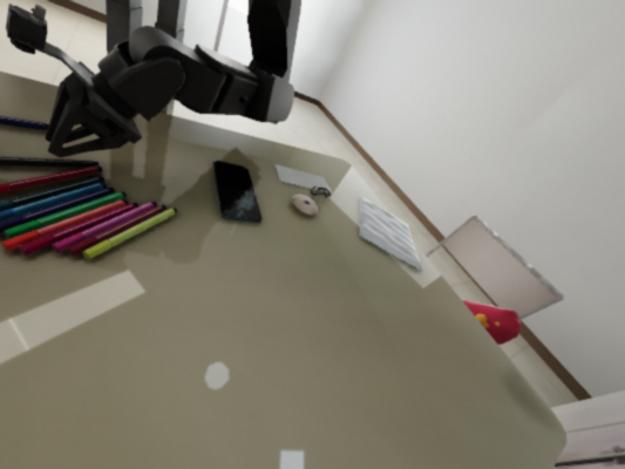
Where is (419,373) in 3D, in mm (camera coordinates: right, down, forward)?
(155, 207, 394)

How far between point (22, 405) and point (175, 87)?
348 millimetres

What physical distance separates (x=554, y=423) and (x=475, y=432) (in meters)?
0.21

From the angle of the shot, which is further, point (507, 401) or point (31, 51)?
point (507, 401)

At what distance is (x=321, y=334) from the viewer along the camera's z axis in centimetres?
35.3

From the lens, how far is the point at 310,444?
256mm

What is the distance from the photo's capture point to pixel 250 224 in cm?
43.3

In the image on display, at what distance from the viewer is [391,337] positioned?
41.6cm

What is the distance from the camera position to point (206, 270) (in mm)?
330

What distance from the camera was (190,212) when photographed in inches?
15.12

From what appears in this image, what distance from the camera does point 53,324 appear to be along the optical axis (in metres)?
0.21

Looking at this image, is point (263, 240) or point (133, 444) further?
point (263, 240)

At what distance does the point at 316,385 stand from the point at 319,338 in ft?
0.19

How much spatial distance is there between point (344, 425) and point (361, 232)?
0.37 meters

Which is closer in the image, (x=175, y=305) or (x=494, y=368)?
(x=175, y=305)

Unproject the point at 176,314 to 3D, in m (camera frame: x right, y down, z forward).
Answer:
(-0.154, 0.090, 0.273)

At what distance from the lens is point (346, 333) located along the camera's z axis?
1.234 feet
